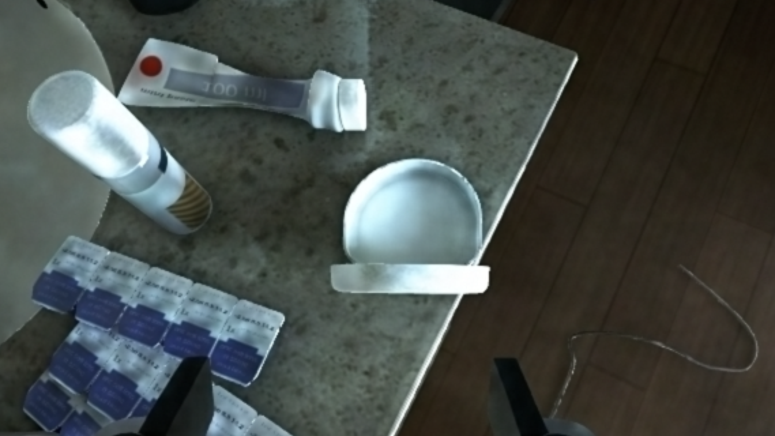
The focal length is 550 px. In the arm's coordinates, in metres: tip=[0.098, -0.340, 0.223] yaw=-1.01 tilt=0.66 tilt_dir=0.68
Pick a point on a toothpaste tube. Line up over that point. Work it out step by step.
Toothpaste tube: at (173, 74)
Where the gripper would land: (383, 385)
Offset right in the picture ≈ -0.141 m
Offset up in the picture ≈ 0.204 m
Picture right, in the arm's axes = (cos(yaw), sin(yaw)) = (cos(-1.01), sin(-1.01)) = (0.532, -0.847)
Picture up, in the arm's axes = (-sin(yaw), cos(yaw)) = (0.847, 0.532)
Move = offset right × picture right + offset up × picture up = -0.141 × (0.532, -0.847) + 0.204 × (0.847, 0.532) = (0.098, 0.228) m
New position = tip + move = (0.098, -0.340) + (0.098, 0.228) = (0.196, -0.112) m
Distance to move = √(0.098² + 0.228²) = 0.248 m
Lined up before moving (within 0.02 m)? 0.248 ≥ 0.02, so no
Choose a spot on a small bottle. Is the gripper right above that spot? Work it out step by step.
Small bottle: at (157, 177)
Where the gripper would land: (383, 385)
Offset right in the picture ≈ -0.112 m
Offset up in the picture ≈ 0.101 m
Picture right, in the arm's axes = (cos(yaw), sin(yaw)) = (cos(-1.01), sin(-1.01)) = (0.532, -0.847)
Picture up, in the arm's axes = (-sin(yaw), cos(yaw)) = (0.847, 0.532)
Move = offset right × picture right + offset up × picture up = -0.112 × (0.532, -0.847) + 0.101 × (0.847, 0.532) = (0.026, 0.149) m
New position = tip + move = (0.098, -0.340) + (0.026, 0.149) = (0.124, -0.191) m
Distance to move = √(0.026² + 0.149²) = 0.151 m
Lined up (within 0.02 m)? 0.151 ≥ 0.02, so no
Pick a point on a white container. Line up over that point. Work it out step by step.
White container: at (399, 200)
Where the gripper would land: (383, 385)
Offset right in the picture ≈ 0.010 m
Offset up in the picture ≈ 0.110 m
Picture right, in the arm's axes = (cos(yaw), sin(yaw)) = (cos(-1.01), sin(-1.01)) = (0.532, -0.847)
Picture up, in the arm's axes = (-sin(yaw), cos(yaw)) = (0.847, 0.532)
Move = offset right × picture right + offset up × picture up = 0.010 × (0.532, -0.847) + 0.110 × (0.847, 0.532) = (0.098, 0.050) m
New position = tip + move = (0.098, -0.340) + (0.098, 0.050) = (0.196, -0.290) m
Distance to move = √(0.098² + 0.050²) = 0.110 m
Lined up before moving (within 0.02 m)? 0.110 ≥ 0.02, so no
